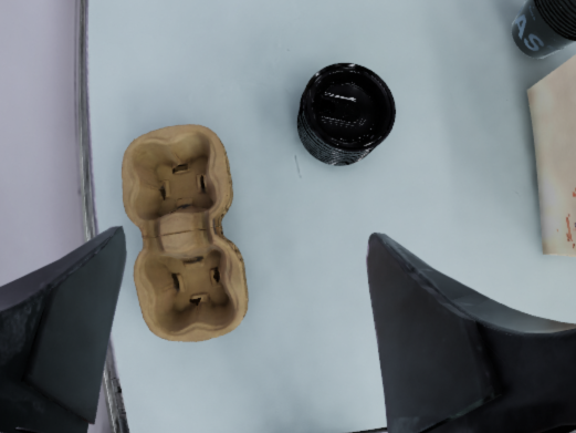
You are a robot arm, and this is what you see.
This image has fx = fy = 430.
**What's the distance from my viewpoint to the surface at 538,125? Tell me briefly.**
It's roughly 46.5 cm from the lens.

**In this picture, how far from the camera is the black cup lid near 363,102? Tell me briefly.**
It's roughly 41.9 cm from the lens.

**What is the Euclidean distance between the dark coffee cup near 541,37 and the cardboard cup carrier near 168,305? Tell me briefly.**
I get 52.9 cm.

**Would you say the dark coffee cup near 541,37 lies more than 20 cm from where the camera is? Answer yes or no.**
Yes.

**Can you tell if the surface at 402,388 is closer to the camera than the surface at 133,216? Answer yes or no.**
Yes.

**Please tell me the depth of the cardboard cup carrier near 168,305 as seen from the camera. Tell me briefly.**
43.0 cm from the camera.

